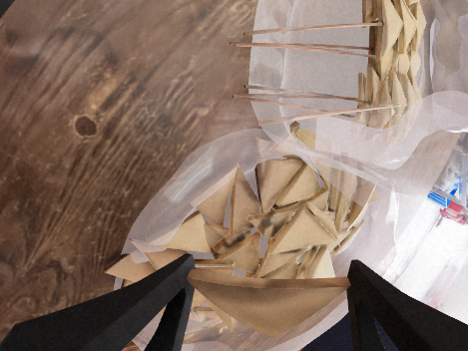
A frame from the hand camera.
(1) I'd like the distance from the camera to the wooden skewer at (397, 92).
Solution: 9.1 inches.
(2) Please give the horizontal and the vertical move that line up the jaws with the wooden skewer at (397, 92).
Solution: Right 4.4 inches; up 2.2 inches.
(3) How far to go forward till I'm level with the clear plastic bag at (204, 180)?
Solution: 3.3 inches.
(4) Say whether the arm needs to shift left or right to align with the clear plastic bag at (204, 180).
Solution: Left.
